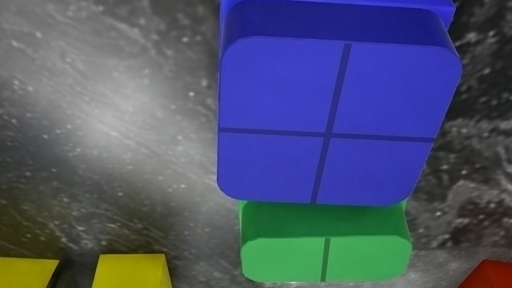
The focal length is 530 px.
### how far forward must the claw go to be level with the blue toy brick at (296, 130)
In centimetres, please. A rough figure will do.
4 cm along the approach axis.

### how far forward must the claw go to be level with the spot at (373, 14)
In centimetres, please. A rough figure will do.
5 cm along the approach axis.

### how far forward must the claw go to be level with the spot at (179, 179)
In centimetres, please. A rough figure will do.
7 cm along the approach axis.

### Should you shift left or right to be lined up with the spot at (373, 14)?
Right, judging by the image.

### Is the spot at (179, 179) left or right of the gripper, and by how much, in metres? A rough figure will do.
0.04 m to the left to line up with the spot at (179, 179).

